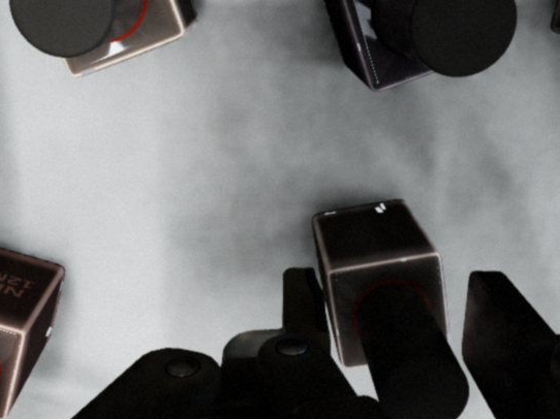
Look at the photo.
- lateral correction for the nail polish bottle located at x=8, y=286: left
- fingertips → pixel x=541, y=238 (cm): 6.7
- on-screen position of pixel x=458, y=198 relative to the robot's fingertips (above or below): above
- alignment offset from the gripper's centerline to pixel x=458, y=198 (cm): 2.7 to the right, 1.1 up
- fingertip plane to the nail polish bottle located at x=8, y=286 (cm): 2.5
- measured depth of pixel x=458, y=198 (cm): 21.1
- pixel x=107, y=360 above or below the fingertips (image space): below
